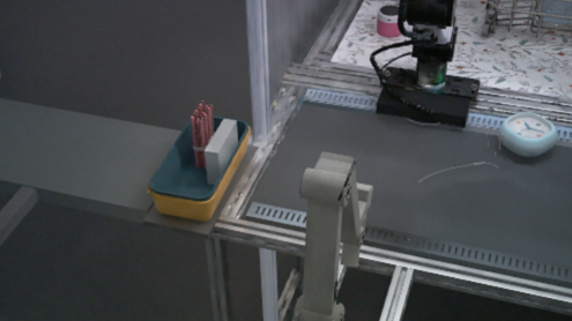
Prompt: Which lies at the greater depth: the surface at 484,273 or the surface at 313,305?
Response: surface at 484,273

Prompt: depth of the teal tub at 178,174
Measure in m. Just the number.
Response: 1.51

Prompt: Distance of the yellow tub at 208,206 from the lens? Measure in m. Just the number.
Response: 1.40

